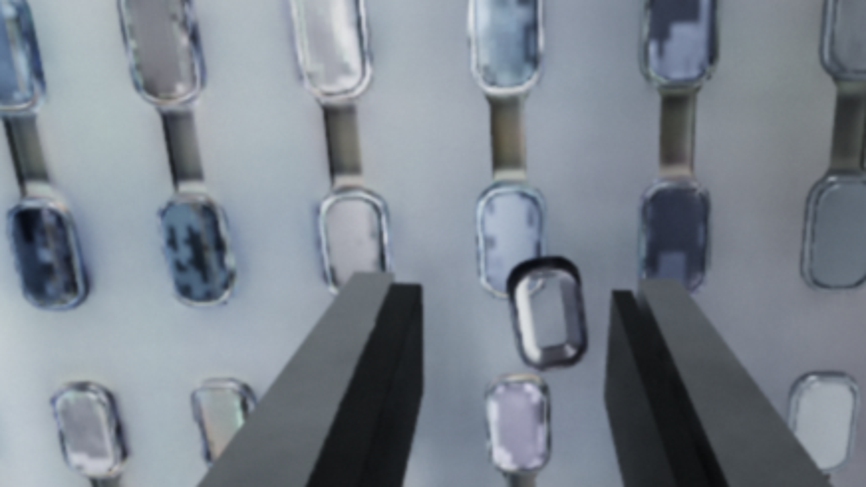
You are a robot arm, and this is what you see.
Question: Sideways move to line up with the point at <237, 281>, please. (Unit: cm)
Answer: Left: 3.7 centimeters.

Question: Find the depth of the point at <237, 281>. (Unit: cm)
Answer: 10.4 centimeters.

